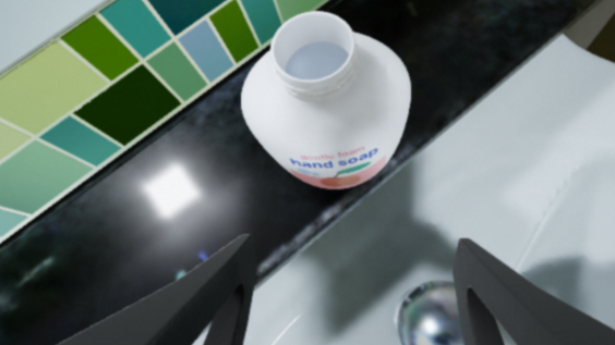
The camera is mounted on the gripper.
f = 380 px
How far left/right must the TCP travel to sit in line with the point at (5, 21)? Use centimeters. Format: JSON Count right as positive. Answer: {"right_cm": -14}
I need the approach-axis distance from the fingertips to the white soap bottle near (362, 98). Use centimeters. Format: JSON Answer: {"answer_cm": 7}
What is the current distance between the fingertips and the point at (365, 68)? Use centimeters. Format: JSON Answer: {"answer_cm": 9}
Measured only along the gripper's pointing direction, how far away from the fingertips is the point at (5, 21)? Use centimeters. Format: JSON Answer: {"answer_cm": 8}
